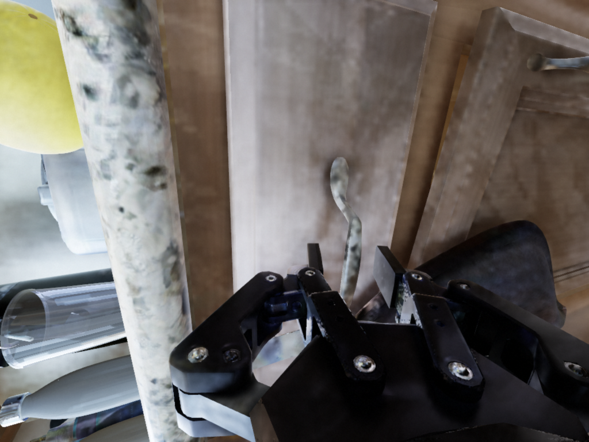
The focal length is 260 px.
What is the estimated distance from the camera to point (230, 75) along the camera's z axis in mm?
133

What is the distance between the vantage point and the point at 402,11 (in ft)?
0.49

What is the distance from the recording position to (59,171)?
1.087 feet

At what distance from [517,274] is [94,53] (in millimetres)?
307

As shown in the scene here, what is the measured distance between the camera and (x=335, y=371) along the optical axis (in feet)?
0.24

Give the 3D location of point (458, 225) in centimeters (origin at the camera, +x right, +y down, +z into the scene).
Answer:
(14.3, 0.4, 22.5)

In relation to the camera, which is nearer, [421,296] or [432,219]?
[421,296]

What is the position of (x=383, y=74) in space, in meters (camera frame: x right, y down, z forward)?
(0.055, -0.090, 0.159)

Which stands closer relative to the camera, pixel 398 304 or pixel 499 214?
pixel 398 304

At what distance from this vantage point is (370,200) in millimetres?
189

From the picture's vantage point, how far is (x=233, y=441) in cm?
23.3

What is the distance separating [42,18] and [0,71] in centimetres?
3.1

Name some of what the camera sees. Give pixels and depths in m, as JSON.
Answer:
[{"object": "grey bottle", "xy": [90, 383], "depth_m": 0.458}, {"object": "clear container", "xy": [60, 312], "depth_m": 0.336}]

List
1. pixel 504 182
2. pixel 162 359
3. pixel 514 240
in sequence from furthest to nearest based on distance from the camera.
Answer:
pixel 504 182 → pixel 514 240 → pixel 162 359

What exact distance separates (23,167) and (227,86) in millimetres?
723

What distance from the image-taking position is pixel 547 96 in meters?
0.21

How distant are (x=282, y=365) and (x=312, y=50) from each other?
0.22m

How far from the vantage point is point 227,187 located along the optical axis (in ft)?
0.54
